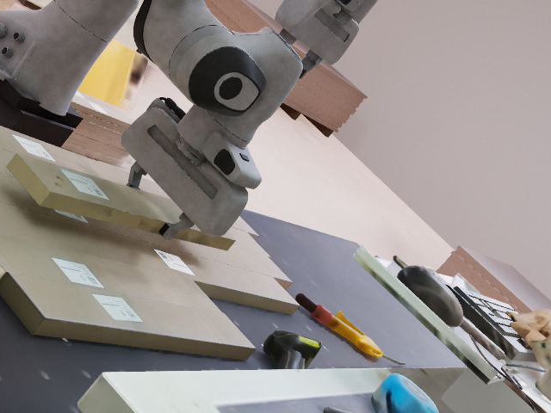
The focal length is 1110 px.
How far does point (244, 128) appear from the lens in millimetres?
1427

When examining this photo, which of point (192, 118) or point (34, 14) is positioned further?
point (34, 14)

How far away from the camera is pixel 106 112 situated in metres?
3.232

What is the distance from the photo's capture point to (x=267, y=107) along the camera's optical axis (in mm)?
1421

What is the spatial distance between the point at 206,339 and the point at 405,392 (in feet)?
1.015

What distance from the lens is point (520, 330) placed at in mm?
1515

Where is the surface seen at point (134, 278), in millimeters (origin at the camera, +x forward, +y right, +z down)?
(1359, -172, 88)

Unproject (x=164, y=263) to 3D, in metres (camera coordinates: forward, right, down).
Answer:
(1.496, -0.149, 0.077)

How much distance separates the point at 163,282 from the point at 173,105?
24.3cm

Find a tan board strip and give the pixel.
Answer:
(61, 180)

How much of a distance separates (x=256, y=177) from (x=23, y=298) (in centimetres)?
43.0

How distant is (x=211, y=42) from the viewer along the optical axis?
4.376 feet

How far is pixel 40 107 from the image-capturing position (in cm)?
176.1

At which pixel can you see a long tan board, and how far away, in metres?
[74,234], 1.340 metres

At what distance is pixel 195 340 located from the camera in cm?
132.5

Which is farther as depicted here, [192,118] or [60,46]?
[60,46]

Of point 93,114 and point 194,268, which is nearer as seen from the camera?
point 194,268

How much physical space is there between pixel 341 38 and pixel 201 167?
1.200 feet

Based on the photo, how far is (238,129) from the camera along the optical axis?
142.3cm
